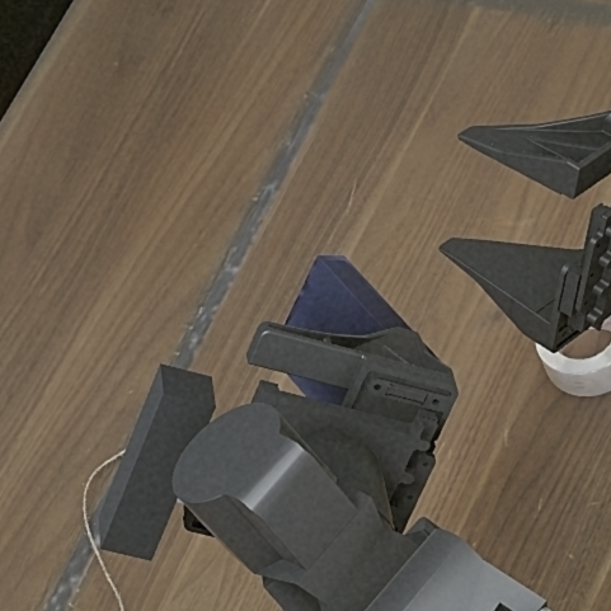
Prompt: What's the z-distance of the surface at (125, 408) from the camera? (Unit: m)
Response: 1.91

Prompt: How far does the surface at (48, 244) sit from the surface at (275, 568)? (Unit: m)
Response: 0.90

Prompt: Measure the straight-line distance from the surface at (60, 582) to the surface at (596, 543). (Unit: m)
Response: 0.38

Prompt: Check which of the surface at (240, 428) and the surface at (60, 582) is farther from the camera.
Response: surface at (60, 582)

